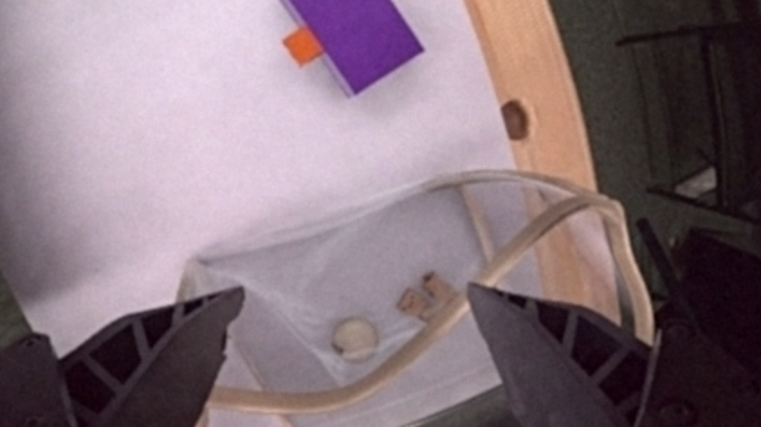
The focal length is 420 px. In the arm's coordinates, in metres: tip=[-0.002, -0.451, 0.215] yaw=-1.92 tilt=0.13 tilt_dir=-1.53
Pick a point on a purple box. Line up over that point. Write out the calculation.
Purple box: pixel (363, 11)
Going straight down, the gripper lands at: (323, 180)
Error right in the picture ≈ 0.027 m
Error up in the picture ≈ 0.121 m
Picture right, in the arm's axes = (cos(yaw), sin(yaw)) = (cos(-1.92), sin(-1.92)) = (-0.342, -0.940)
Picture up, in the arm's axes = (-sin(yaw), cos(yaw)) = (0.940, -0.342)
Move = error right × picture right + error up × picture up = 0.027 × (-0.342, -0.940) + 0.121 × (0.940, -0.342) = (0.105, -0.067) m
New position = tip + move = (-0.002, -0.451) + (0.105, -0.067) = (0.103, -0.518) m
Distance to move = √(0.105² + (-0.067)²) = 0.125 m
Lined up already (within 0.02 m)? 0.125 ≥ 0.02, so no
